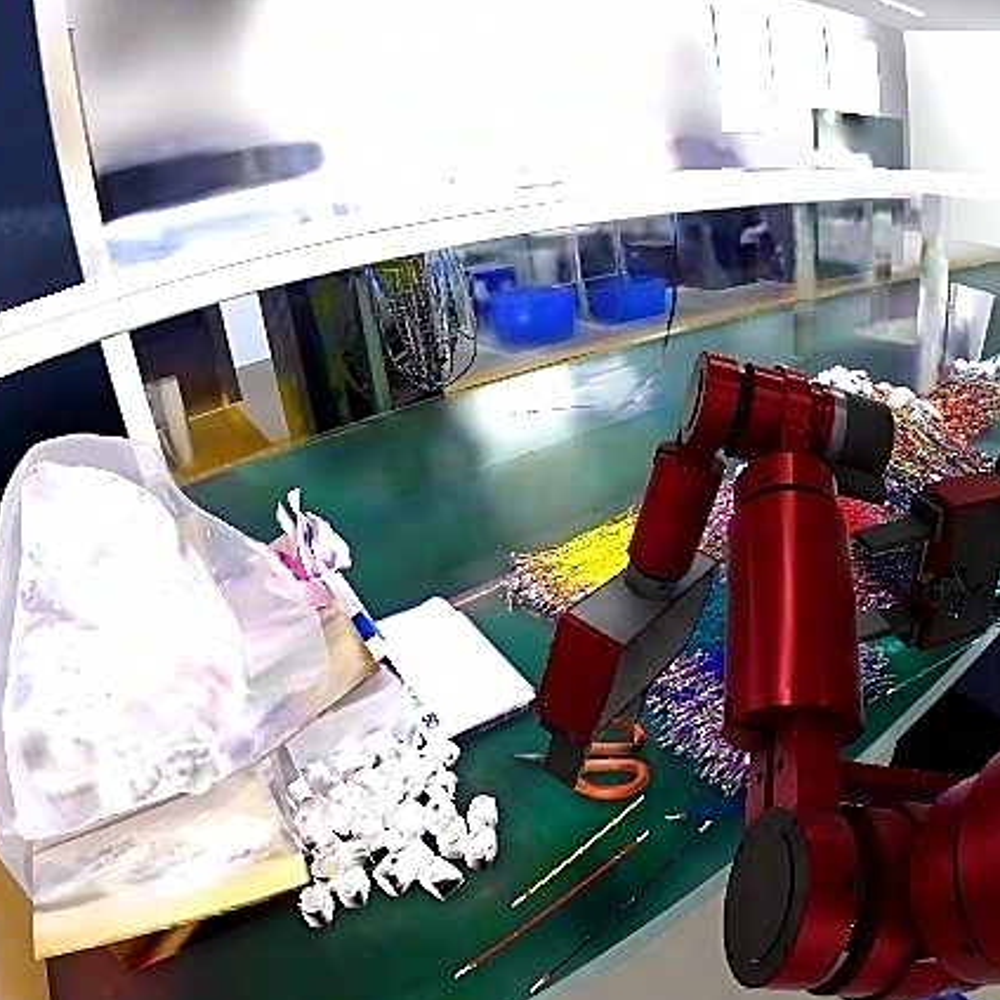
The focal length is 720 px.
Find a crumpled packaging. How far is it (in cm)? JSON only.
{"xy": [317, 593], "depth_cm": 55.2}
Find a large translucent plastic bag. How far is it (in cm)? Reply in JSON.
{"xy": [86, 741], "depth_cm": 38.6}
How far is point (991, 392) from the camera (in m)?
1.24
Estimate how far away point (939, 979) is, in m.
0.21
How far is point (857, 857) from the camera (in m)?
0.22
